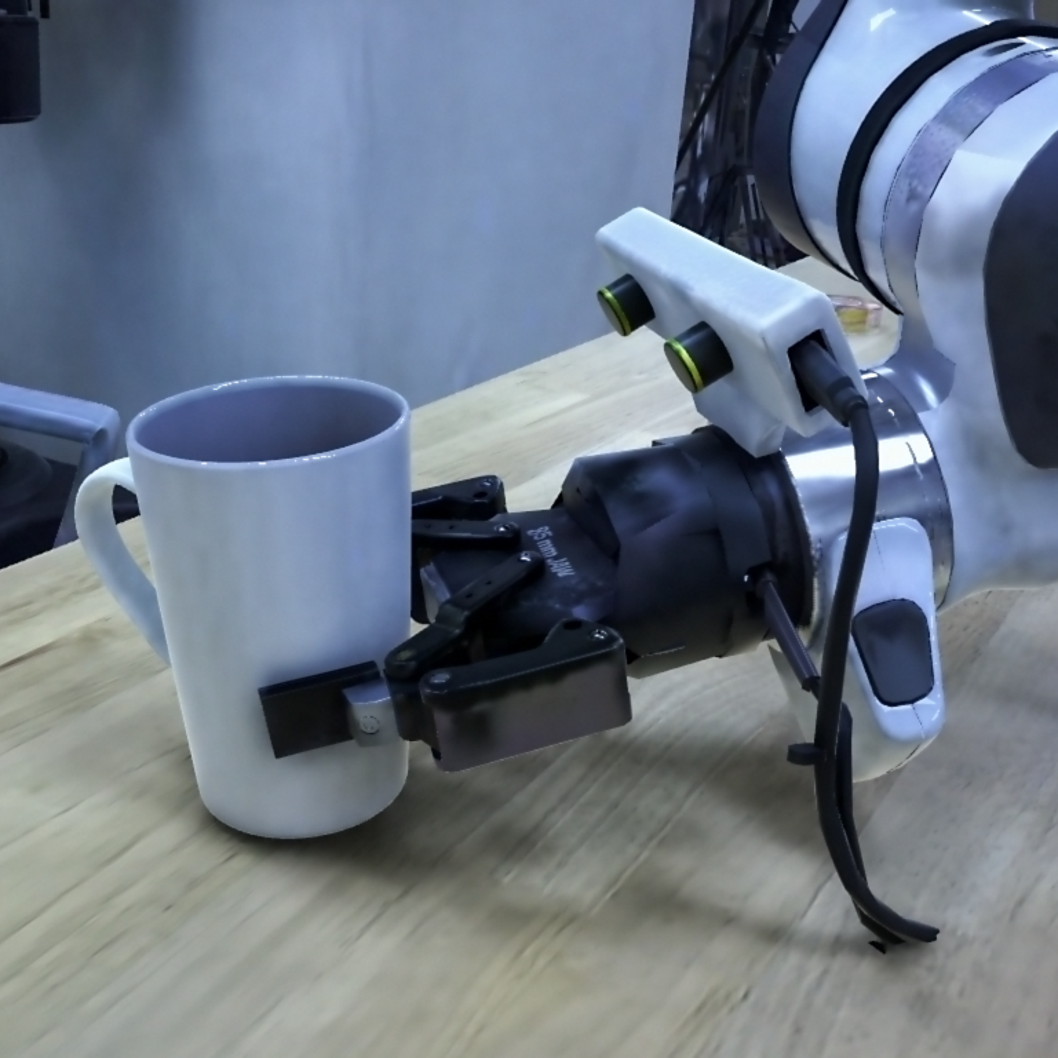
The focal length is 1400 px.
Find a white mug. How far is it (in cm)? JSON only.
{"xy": [247, 573], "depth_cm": 39.3}
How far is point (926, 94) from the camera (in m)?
0.43
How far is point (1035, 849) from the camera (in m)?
0.46
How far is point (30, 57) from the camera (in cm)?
169.2
